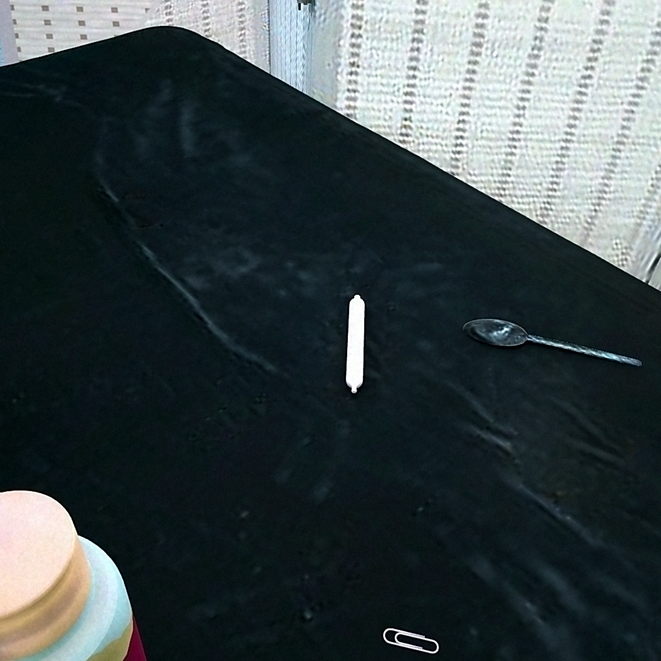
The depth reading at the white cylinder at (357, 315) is 51.4 centimetres.
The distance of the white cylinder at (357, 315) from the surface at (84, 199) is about 28.5 centimetres.
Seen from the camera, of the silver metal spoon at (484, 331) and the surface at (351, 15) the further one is the surface at (351, 15).
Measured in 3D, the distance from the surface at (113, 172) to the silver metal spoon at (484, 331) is 37.9 centimetres.
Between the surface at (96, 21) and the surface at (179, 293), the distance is 92.9 centimetres.
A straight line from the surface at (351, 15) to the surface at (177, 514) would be 58.6 centimetres long.
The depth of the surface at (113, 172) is 66.5 centimetres.
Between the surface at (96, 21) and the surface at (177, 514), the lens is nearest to the surface at (177, 514).
